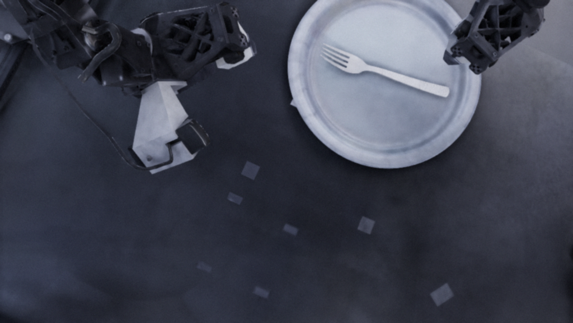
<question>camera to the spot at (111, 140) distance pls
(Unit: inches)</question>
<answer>22.2 inches</answer>
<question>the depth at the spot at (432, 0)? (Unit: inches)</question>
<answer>34.0 inches</answer>
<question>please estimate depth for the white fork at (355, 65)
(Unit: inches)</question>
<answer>33.7 inches</answer>
